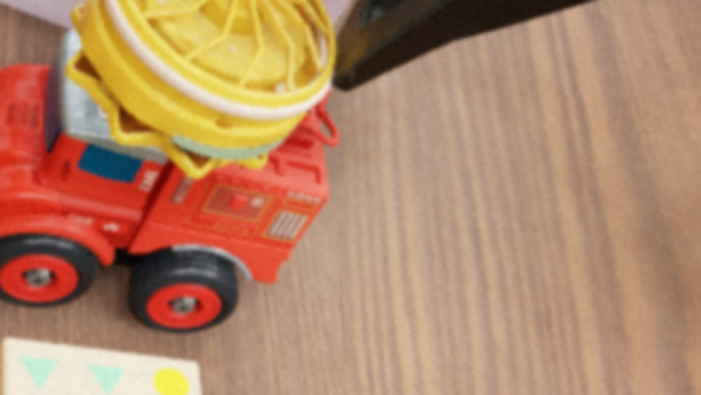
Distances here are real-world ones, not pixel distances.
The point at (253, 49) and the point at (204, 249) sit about 12.4cm from each other.
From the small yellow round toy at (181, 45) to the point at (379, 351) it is 20.2cm.
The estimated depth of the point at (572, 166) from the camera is 54.3cm.
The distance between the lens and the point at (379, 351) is 43.3cm.
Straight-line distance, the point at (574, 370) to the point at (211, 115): 25.2cm.
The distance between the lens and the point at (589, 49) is 60.1cm.
